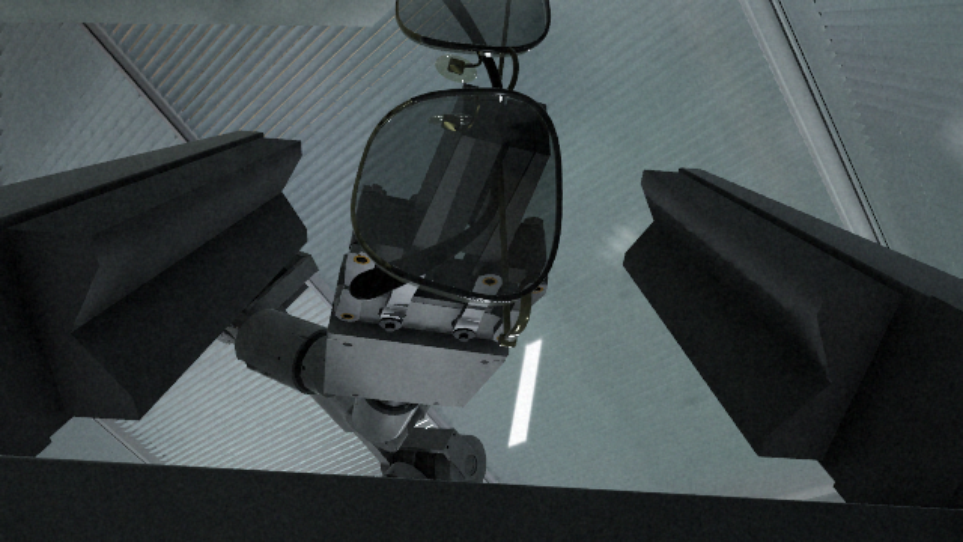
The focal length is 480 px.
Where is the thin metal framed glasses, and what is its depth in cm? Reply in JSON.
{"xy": [458, 196], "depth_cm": 10.6}
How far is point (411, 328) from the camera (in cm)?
23.4
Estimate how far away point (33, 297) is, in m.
0.045
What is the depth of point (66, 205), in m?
0.049
